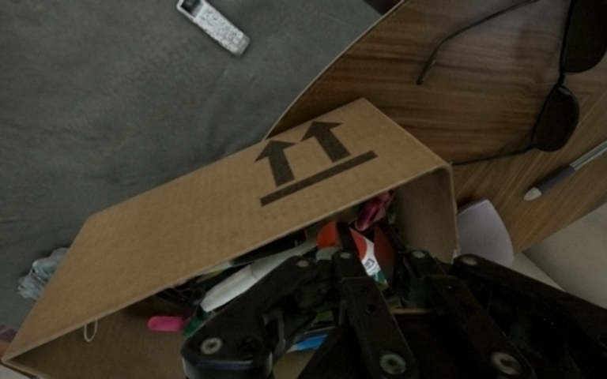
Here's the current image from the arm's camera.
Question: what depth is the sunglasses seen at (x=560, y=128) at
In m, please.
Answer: 0.260 m

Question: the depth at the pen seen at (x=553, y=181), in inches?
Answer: 12.8 in

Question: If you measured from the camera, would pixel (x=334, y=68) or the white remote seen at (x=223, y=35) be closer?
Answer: Pixel (x=334, y=68)

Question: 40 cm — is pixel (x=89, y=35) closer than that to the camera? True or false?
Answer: False

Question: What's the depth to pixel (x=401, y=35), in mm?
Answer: 204 mm

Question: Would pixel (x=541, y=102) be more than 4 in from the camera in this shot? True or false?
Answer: True

